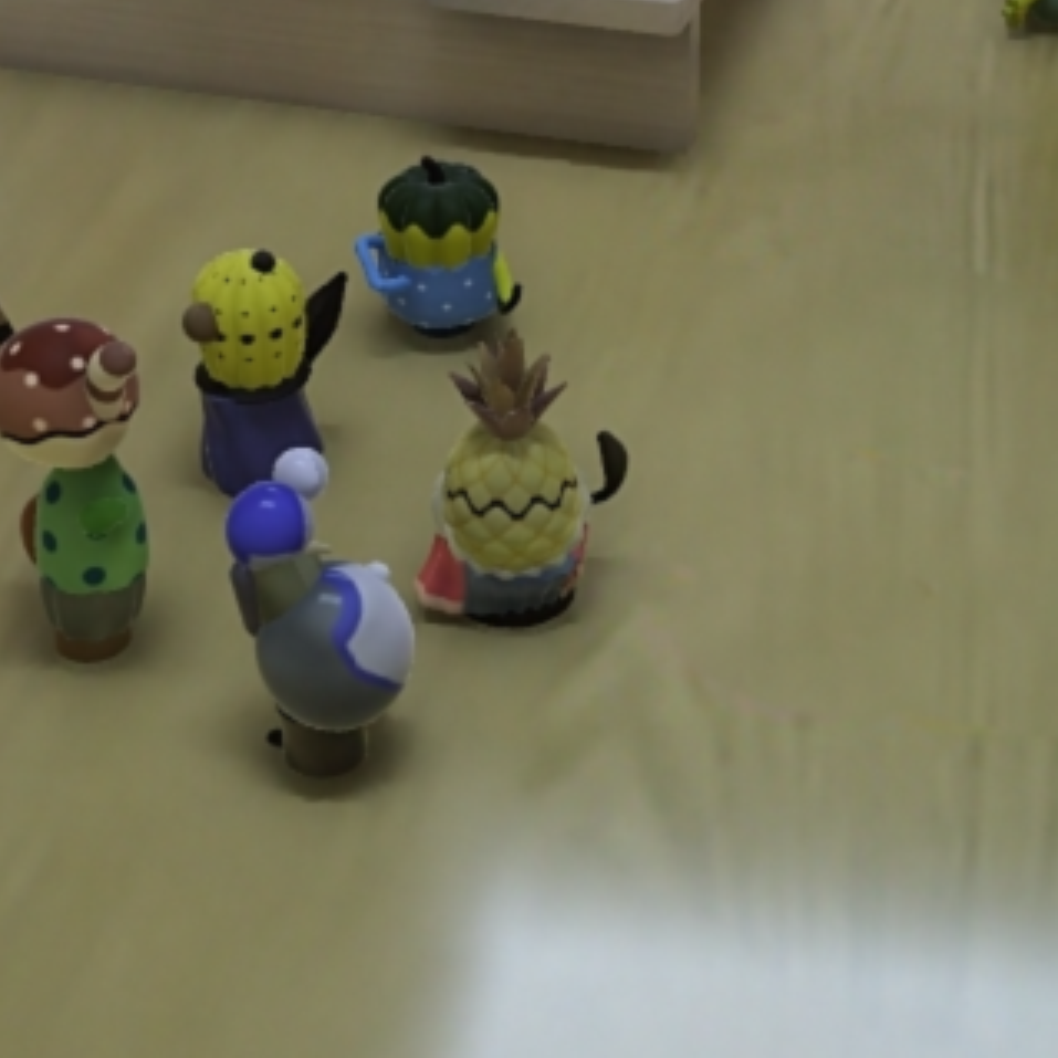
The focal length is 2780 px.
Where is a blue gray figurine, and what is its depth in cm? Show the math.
Position in the image: (310, 628)
Opposite edges: (246, 628), (397, 593)
Apparent span = √((397 - 246)² + (628 - 593)²) = 155 px
True span ≈ 2.7 cm
Depth = focal length · true span / apparent span = 2780 · 2.7 / 155 = 48.4 cm
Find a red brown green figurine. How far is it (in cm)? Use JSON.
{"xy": [94, 402], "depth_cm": 49.1}
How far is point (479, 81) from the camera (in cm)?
71.3
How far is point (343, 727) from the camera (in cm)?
48.9
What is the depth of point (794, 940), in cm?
46.6
